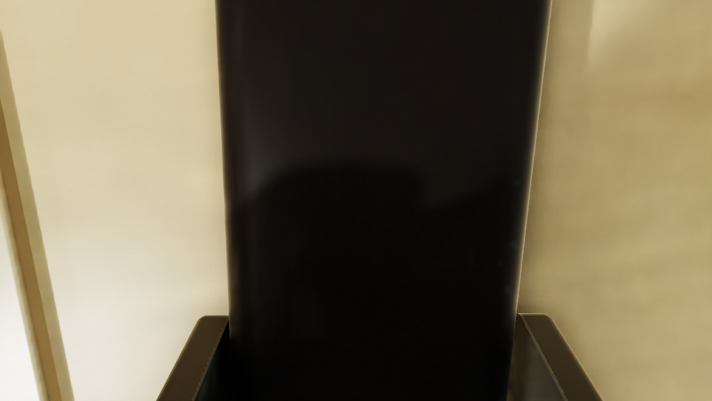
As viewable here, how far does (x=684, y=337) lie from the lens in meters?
0.12

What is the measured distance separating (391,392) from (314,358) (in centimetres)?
1.5

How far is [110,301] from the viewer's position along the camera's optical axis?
118 mm

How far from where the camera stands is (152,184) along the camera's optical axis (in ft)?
0.37

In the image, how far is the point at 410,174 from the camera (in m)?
0.08

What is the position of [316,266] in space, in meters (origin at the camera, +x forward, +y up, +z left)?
(0.082, -0.011, 0.007)

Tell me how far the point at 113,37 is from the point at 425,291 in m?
0.09

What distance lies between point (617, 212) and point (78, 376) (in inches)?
5.29

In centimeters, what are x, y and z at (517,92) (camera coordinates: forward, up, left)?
(7.7, 1.7, -2.5)

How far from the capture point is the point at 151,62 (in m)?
0.11

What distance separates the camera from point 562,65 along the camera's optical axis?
10.9 centimetres

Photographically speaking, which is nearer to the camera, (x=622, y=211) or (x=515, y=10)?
(x=515, y=10)

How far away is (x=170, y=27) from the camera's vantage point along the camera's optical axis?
10.8 centimetres

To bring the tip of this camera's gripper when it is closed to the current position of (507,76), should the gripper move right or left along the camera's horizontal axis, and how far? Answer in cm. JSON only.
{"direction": "right", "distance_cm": 2.0}

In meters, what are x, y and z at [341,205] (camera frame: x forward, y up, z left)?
(0.080, -0.001, 0.002)

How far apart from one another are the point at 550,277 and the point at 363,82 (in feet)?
0.23

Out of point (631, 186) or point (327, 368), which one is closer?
point (327, 368)

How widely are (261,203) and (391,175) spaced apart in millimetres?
22

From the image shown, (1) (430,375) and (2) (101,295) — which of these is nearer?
(1) (430,375)

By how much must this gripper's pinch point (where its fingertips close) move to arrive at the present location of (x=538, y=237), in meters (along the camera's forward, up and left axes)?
(0.006, 0.023, -0.039)

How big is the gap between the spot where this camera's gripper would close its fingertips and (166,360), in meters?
0.05

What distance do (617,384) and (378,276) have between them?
7.9 cm

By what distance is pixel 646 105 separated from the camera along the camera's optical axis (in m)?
0.11

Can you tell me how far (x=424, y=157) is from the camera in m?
0.08
